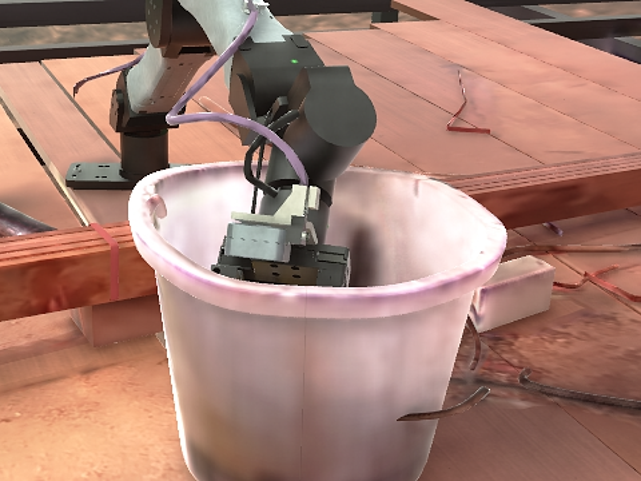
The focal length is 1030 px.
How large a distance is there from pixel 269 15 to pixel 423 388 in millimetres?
377

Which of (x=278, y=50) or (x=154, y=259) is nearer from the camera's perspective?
(x=154, y=259)

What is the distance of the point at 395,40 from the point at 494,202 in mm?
1116

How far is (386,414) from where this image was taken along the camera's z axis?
70.9 cm

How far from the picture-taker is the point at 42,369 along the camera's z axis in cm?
93.7

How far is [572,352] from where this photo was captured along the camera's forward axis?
100.8 cm

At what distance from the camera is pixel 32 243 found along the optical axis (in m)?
0.918

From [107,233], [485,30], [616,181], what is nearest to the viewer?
[107,233]

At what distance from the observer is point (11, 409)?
87.6cm

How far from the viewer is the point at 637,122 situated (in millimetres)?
1746

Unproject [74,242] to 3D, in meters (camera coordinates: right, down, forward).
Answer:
(-0.222, 0.002, 0.930)

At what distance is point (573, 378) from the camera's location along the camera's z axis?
96.2 cm

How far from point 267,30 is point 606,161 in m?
0.594

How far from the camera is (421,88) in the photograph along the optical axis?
1.871 meters

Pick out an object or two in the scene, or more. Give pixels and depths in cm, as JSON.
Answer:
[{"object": "long thin rod", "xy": [592, 398], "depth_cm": 91.9}, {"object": "long thin curved strip", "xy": [628, 247], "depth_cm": 123.5}]

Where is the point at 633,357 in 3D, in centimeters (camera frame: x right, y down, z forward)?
(30.9, 11.5, 100.4)

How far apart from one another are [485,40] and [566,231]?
1067mm

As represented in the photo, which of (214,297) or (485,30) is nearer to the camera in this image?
(214,297)
